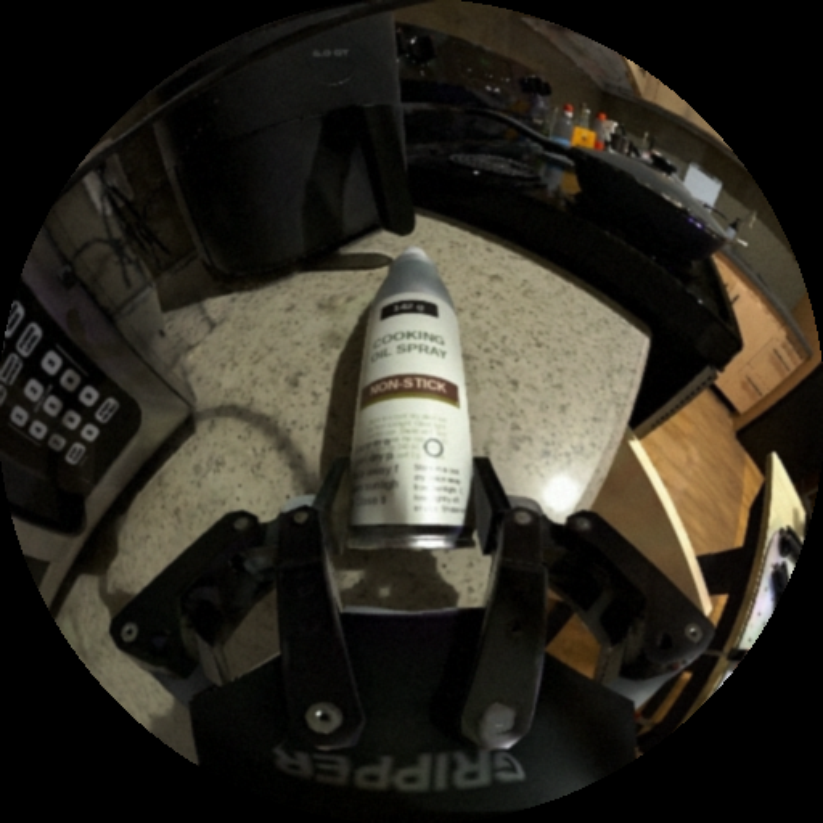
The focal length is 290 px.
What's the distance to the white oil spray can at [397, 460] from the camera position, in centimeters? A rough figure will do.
10 cm
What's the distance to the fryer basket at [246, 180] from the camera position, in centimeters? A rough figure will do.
15 cm
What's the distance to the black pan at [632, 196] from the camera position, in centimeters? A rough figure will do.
18 cm
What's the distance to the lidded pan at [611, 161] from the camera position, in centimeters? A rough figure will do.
17 cm
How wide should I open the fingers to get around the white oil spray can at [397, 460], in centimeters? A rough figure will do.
5 cm
